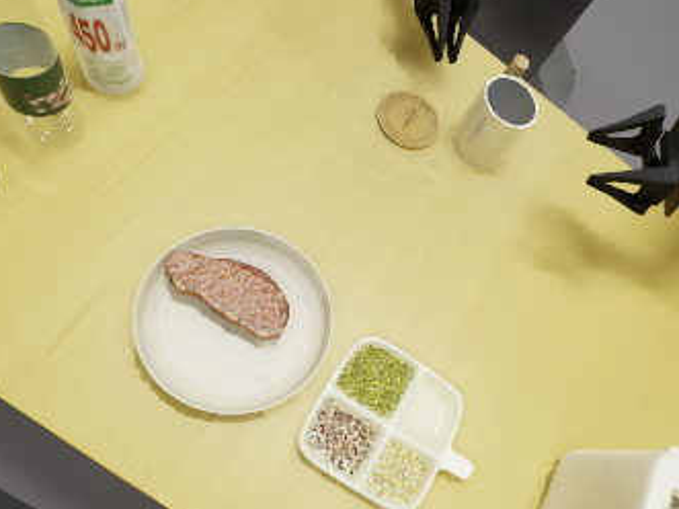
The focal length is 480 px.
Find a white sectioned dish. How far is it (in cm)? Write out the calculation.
Location: (417, 419)
Edge pixels: (325, 387), (469, 477)
Size in pixels = √((469 - 325)² + (477 - 387)²) = 170 px
Real size ≈ 19.7 cm
Depth = focal length × real size / size in pixels = 480 × 19.7 / 170 = 55.6 cm
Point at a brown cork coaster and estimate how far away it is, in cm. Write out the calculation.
Location: (398, 111)
Edge pixels: (384, 96), (431, 143)
Size in pixels = √((431 - 384)² + (143 - 96)²) = 66 px
Real size ≈ 9.7 cm
Depth = focal length × real size / size in pixels = 480 × 9.7 / 66 = 70.5 cm
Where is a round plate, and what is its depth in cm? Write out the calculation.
Location: (216, 372)
Edge pixels: (133, 321), (331, 321)
Size in pixels = 331 - 133 = 198 px
Real size ≈ 21.1 cm
Depth = focal length × real size / size in pixels = 480 × 21.1 / 198 = 51.2 cm
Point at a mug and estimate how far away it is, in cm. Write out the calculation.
Location: (478, 142)
Edge pixels: (478, 94), (523, 135)
Size in pixels = √((523 - 478)² + (135 - 94)²) = 61 px
Real size ≈ 8.1 cm
Depth = focal length × real size / size in pixels = 480 × 8.1 / 61 = 63.7 cm
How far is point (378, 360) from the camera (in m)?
0.582
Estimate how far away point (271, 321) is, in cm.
53.7
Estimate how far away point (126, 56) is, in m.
0.546
